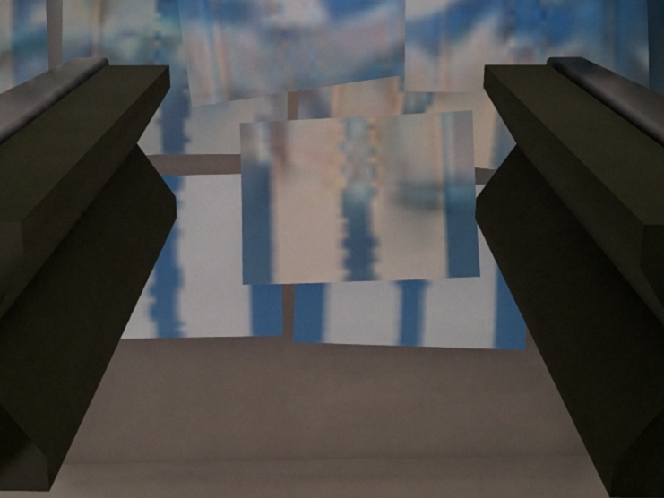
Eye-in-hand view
Compute the depth of the small striped packet at (x=333, y=204) in camera coordinates. Maybe 125 mm.
From the camera's point of view, which is nearer: the spot at pixel (x=495, y=90) or the spot at pixel (x=506, y=385)? The spot at pixel (x=495, y=90) is closer.
is the spot at pixel (x=357, y=72) closer than 300 mm to the camera
Answer yes or no. yes
I'd like to know which is nearer the camera: the spot at pixel (x=243, y=427) or the spot at pixel (x=623, y=184). The closer one is the spot at pixel (x=623, y=184).
What's the camera's distance to the spot at pixel (x=236, y=81)? About 126 mm.
Checking: how far is the spot at pixel (x=153, y=249) from my camera right now? Estimated at 105 mm.
In three-dimensional space, how far apart are the spot at pixel (x=243, y=427) and the small striped packet at (x=333, y=204)? Looks like 33 mm.
